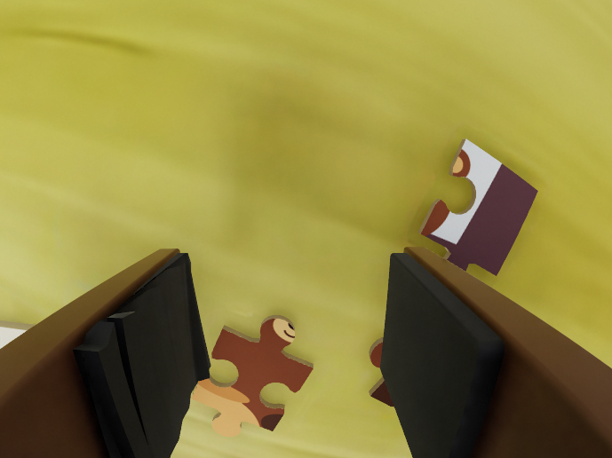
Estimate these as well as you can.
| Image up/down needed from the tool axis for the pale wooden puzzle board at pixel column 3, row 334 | down |
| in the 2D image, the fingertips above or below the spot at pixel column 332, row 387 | above |
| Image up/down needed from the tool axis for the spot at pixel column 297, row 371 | down |
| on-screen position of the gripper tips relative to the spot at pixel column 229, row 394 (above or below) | above |
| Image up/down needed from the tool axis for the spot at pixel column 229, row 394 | down |
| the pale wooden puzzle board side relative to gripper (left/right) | left |
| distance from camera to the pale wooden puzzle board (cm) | 9.5 |
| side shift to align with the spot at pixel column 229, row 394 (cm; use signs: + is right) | -2.0 |
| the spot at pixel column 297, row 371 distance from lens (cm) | 10.1 |
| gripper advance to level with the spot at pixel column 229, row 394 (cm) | 2.6 |
